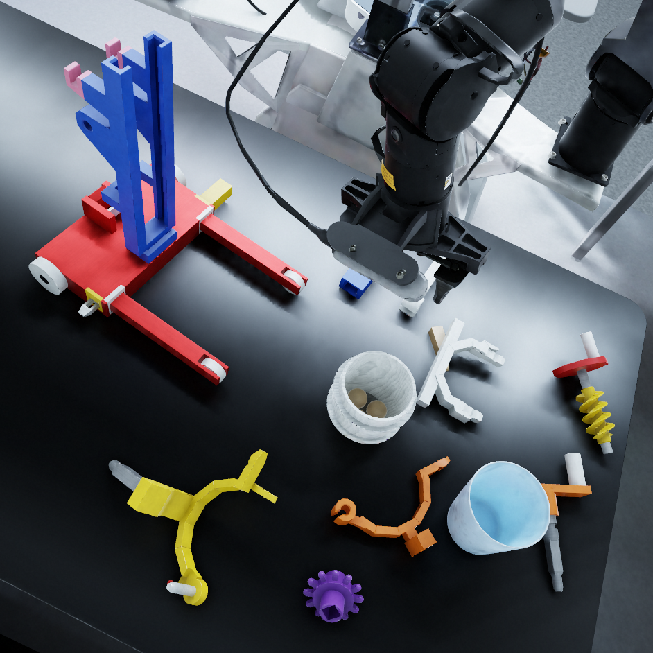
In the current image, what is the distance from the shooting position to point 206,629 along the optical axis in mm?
530

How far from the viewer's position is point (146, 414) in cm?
61.2

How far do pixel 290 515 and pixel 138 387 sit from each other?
0.193 metres

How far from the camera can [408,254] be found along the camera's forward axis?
774 mm

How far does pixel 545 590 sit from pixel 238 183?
560 mm

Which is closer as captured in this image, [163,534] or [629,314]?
[163,534]

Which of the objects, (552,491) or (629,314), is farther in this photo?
(629,314)

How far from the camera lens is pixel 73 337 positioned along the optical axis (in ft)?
2.090

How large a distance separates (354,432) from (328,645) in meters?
0.185

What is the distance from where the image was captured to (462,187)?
111.2 cm

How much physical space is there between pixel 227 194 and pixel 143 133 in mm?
179

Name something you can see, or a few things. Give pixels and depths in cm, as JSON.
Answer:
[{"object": "worm screw", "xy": [573, 370], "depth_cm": 69.1}, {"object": "mast", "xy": [132, 87], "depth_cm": 47.6}, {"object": "blue cup", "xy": [491, 514], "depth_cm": 62.5}, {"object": "yellow branching bracket", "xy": [150, 499], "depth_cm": 51.6}, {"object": "crank", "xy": [576, 484], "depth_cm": 64.3}, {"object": "barrel-shaped container", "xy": [396, 389], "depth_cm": 63.7}]

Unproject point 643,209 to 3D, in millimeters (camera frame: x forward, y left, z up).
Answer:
(1919, -967, 358)

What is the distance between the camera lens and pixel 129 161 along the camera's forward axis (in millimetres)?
530

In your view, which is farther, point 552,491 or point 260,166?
point 260,166

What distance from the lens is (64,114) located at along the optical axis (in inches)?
30.70

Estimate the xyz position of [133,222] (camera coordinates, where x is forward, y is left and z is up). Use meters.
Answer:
(0.600, 0.182, 0.098)

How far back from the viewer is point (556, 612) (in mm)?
592
